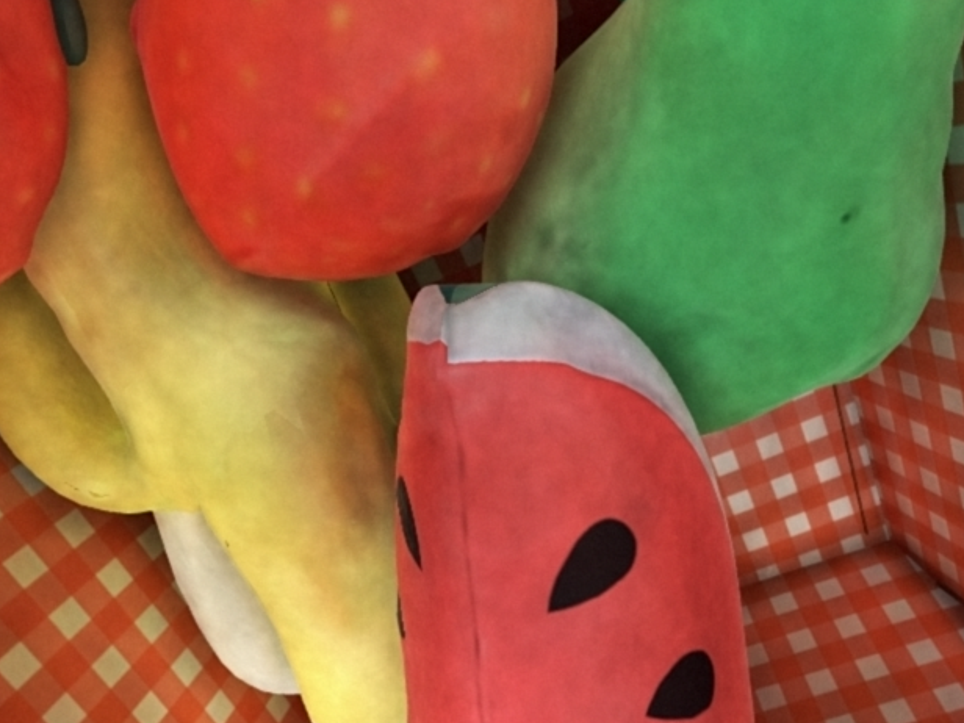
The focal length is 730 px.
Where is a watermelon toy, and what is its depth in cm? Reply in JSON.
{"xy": [593, 603], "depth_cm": 8.1}
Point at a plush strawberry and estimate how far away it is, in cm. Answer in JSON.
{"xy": [377, 7], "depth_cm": 7.0}
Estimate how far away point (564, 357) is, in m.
0.08
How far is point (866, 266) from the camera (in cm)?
8.5
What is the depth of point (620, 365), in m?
0.08
